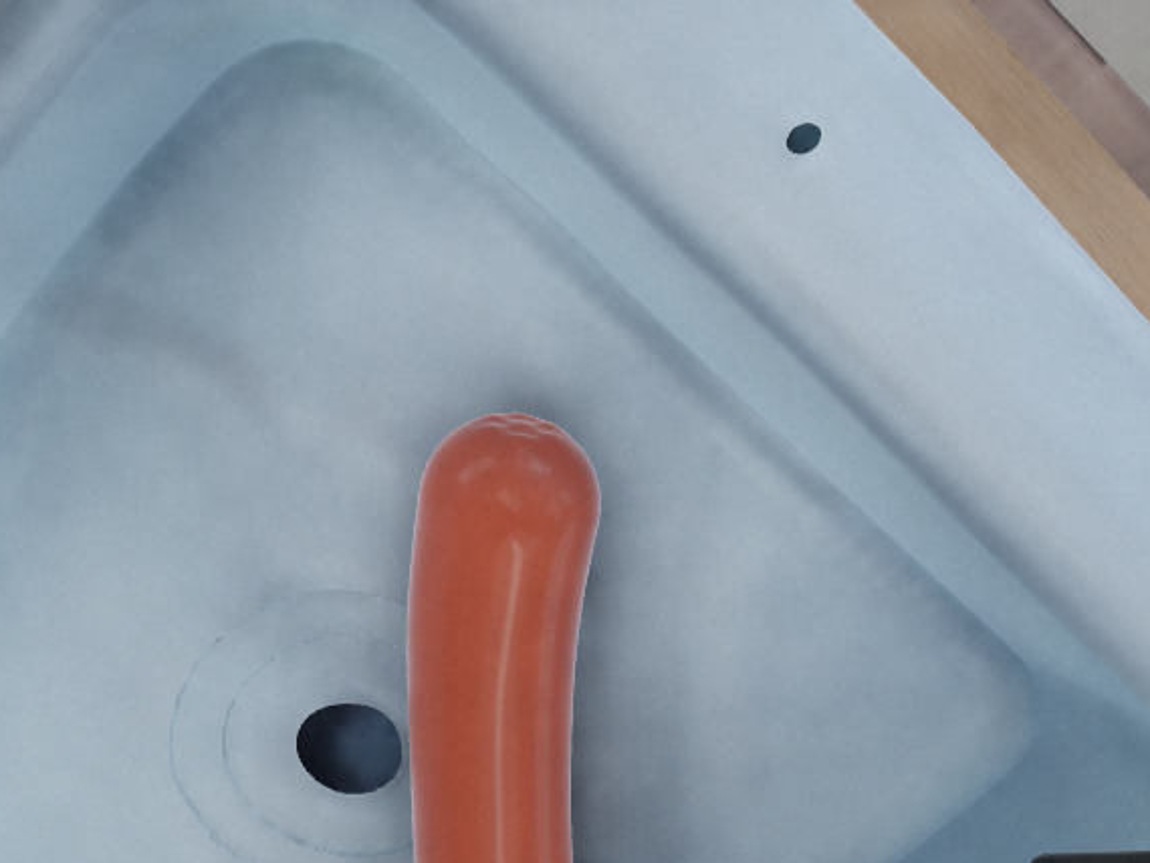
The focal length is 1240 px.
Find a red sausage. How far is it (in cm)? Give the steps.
Location: (523, 615)
Opposite edges: (407, 637), (576, 650)
Span in the image = sqrt((576 - 407)**2 + (650 - 637)**2) = 169 px
Actual span ~ 2.5 cm
Distance from the camera = focal length * actual span / span in the image = 1240 * 2.5 / 169 = 18.3 cm
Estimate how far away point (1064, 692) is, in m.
0.19
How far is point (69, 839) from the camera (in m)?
0.22
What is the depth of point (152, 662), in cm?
20.7
